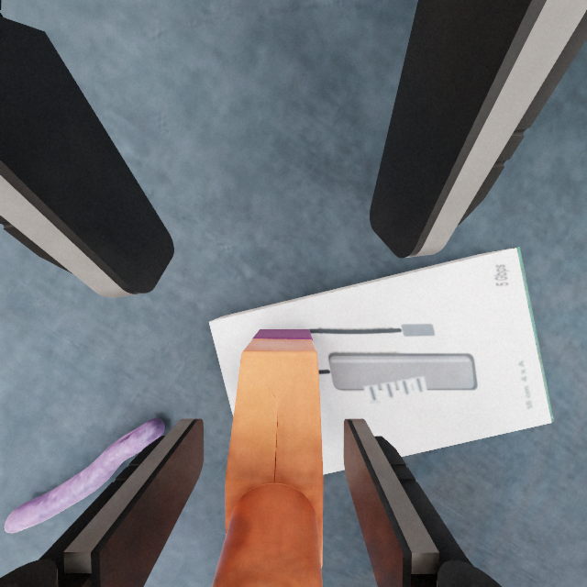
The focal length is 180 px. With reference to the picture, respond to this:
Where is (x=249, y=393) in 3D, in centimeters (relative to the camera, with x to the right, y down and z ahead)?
(-1.7, 3.7, 6.8)

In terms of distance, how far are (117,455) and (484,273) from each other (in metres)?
0.26

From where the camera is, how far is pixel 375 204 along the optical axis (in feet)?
0.16

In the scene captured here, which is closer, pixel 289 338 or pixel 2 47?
pixel 2 47

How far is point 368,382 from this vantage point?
0.11 m

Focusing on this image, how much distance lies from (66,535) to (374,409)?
12.6 centimetres

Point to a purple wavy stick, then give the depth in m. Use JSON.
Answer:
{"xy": [128, 446], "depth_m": 0.123}

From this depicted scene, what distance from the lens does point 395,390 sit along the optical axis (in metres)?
0.11

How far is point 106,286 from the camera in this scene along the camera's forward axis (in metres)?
0.04

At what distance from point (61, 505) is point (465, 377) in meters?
0.28

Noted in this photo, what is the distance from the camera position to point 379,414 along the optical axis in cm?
11.4

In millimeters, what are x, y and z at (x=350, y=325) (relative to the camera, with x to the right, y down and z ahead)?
(35, 19, 112)

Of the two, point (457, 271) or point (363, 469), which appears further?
point (457, 271)

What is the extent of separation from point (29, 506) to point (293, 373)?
226mm

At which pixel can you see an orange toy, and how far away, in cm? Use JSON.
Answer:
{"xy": [278, 471], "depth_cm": 5.8}

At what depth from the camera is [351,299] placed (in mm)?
112

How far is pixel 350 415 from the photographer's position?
11.5cm

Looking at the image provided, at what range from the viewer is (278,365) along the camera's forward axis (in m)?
0.07

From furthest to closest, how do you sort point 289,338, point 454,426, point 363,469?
point 454,426 → point 289,338 → point 363,469
